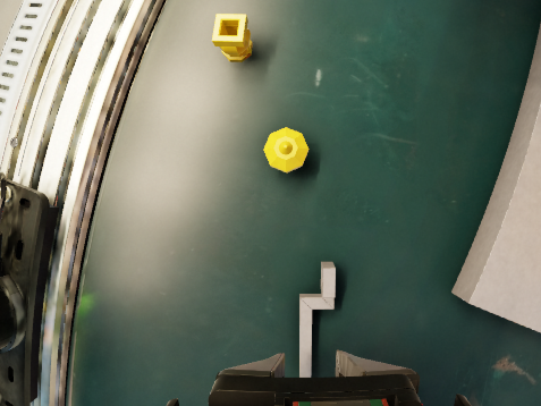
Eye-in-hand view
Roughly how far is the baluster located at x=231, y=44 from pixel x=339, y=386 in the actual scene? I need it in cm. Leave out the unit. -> 19.4
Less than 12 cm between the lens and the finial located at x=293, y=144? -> no
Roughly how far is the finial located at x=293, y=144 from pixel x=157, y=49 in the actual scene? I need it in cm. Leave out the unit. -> 12.8
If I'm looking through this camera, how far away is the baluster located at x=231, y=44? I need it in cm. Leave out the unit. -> 21.7
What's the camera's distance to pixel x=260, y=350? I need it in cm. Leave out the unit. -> 25.0
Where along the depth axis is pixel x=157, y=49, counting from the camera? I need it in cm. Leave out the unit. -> 25.2
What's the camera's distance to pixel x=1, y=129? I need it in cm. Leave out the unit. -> 26.3
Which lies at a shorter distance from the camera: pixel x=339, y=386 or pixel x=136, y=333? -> pixel x=339, y=386
